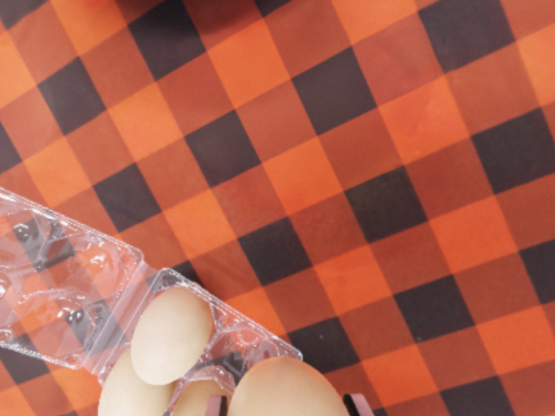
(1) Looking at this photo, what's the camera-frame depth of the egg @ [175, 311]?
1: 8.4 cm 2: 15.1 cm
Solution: 2
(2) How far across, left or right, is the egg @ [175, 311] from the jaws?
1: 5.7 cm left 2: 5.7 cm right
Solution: 1
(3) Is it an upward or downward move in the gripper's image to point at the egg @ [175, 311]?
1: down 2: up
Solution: 2
